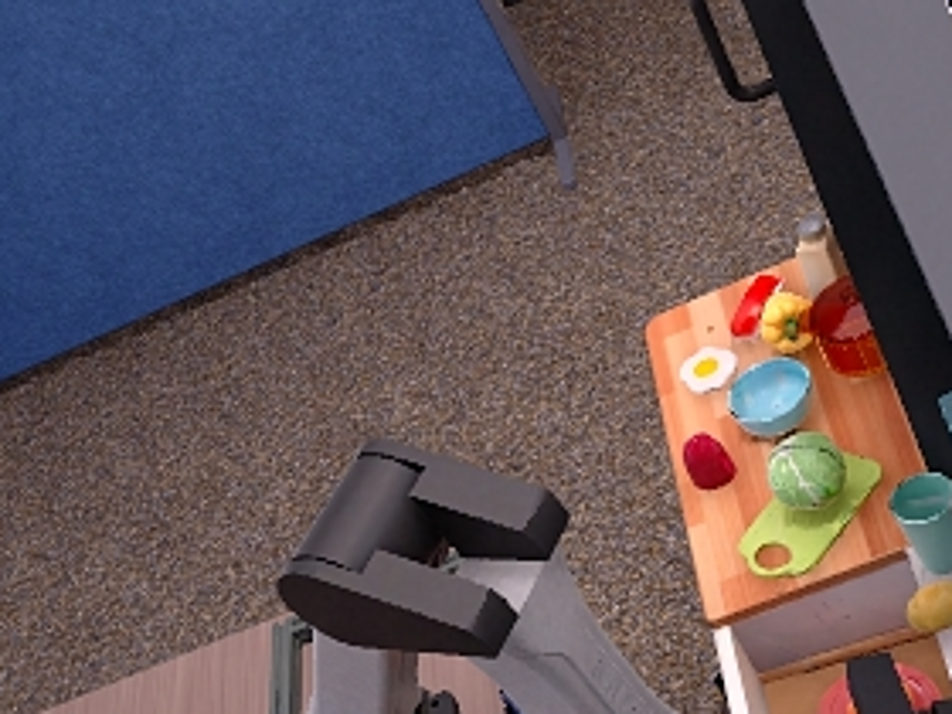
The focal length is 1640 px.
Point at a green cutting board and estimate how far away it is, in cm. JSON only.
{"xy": [804, 549], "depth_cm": 126.1}
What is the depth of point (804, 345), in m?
1.41
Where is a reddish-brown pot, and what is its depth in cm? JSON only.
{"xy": [841, 362], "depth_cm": 135.9}
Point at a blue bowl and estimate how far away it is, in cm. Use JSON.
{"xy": [780, 382], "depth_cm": 139.5}
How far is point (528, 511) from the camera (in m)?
0.81
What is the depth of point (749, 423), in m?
1.35
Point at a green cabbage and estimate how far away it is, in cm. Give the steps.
Position in the image: (807, 467)
Endpoints: (807, 432), (807, 509)
Span in pixels = 509 - 432 = 77 px
Real span: about 5.9 cm
Depth = focal length * real span / span in pixels = 1640 * 5.9 / 77 = 125.7 cm
